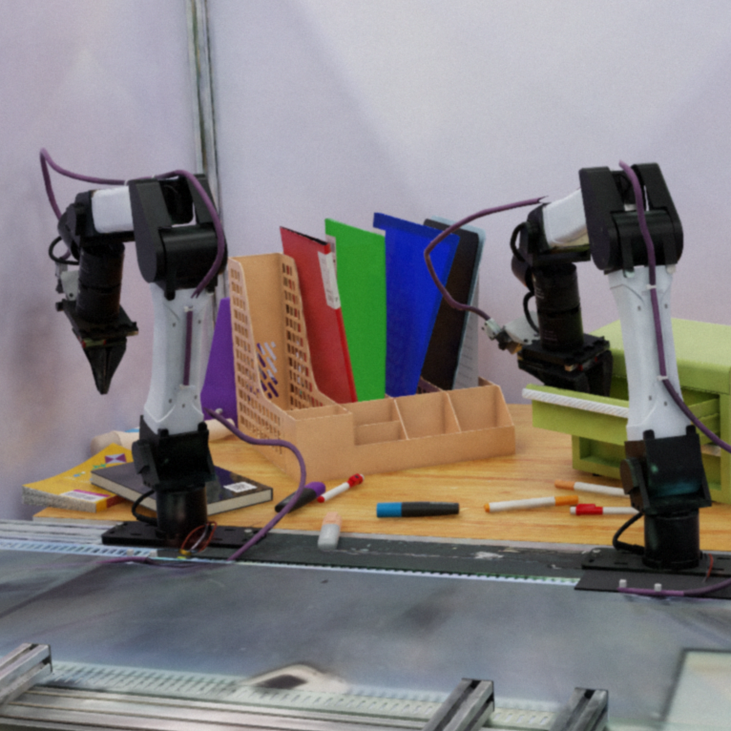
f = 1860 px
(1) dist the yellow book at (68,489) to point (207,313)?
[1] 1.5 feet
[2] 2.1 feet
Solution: [2] 2.1 feet
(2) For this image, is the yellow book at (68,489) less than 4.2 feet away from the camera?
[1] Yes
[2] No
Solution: [2] No
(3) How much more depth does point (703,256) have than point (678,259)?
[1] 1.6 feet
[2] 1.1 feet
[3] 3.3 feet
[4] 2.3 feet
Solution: [4] 2.3 feet
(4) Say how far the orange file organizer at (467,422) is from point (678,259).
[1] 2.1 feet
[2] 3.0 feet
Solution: [1] 2.1 feet
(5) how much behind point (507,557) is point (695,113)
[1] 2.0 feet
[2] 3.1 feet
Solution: [1] 2.0 feet
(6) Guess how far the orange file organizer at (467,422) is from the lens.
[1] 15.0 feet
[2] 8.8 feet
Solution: [2] 8.8 feet
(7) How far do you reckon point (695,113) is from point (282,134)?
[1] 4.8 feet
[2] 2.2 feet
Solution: [2] 2.2 feet
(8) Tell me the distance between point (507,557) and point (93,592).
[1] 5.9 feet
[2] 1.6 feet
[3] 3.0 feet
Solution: [2] 1.6 feet
